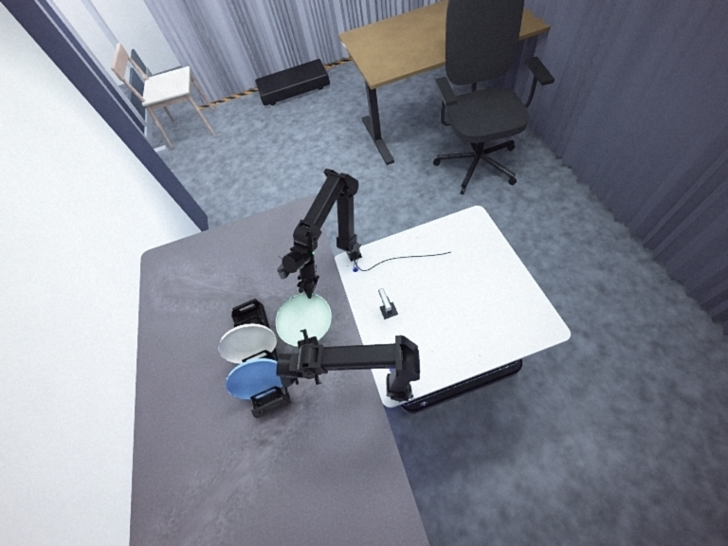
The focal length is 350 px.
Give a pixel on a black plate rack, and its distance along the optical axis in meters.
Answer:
(279, 394), 1.253 meters

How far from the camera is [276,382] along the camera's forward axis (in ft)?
4.156

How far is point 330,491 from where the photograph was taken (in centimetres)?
110.3

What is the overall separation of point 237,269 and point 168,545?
3.280 ft

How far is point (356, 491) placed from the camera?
3.585ft

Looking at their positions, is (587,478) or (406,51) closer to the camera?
(587,478)

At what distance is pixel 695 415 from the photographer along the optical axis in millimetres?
1713

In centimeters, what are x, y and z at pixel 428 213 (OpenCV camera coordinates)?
(47.6, -43.4, 256.7)

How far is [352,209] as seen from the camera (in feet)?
4.337

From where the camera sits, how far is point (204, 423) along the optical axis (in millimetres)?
1264

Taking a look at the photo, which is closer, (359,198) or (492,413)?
(492,413)

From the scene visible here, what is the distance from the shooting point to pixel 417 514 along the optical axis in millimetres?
1042

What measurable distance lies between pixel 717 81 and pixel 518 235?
1.137 meters

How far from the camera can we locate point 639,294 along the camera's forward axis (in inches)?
80.86

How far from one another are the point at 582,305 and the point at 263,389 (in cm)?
184.7

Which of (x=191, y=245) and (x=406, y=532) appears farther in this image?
(x=191, y=245)

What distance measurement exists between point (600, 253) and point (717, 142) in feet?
2.587

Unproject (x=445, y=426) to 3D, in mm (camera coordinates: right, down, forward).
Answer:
(431, 804, 1840)
